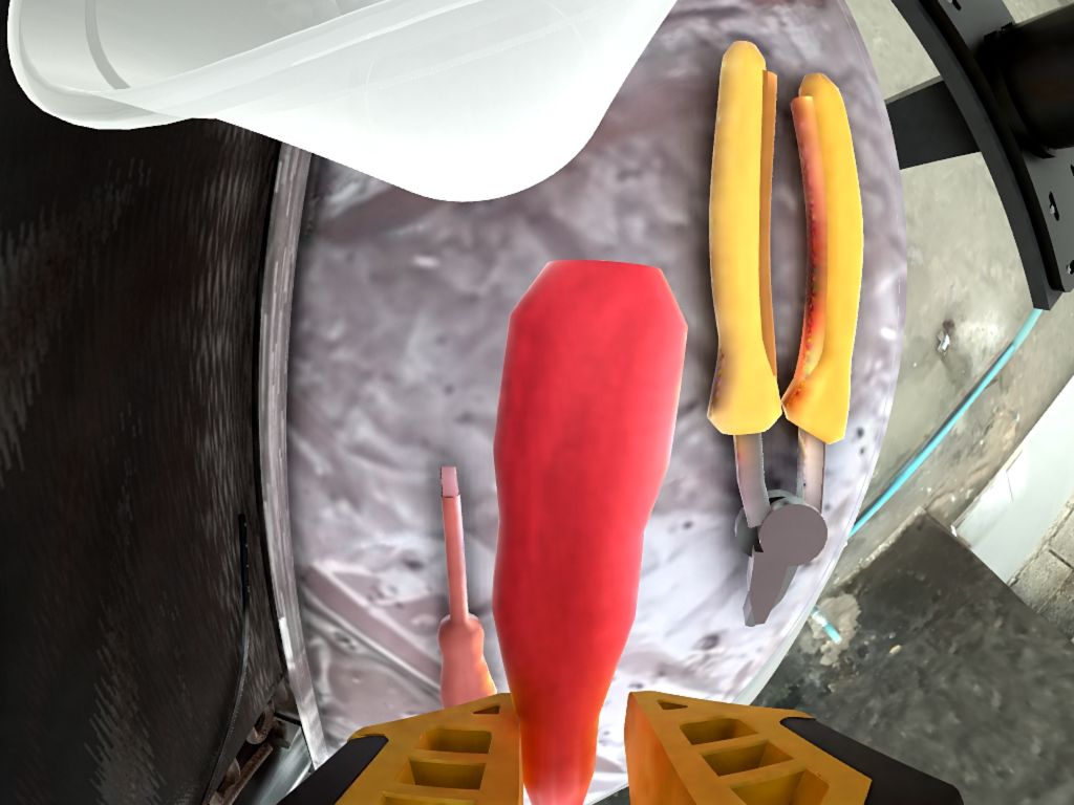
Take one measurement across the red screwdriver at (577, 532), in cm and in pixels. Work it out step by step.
Real size ~ 1.9 cm
Endpoints: (498, 523), (642, 541)
Apparent size = sqrt((642 - 498)**2 + (541 - 523)**2) = 145 px
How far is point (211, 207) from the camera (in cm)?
10.4
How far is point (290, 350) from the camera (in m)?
0.156
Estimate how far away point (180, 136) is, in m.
0.082
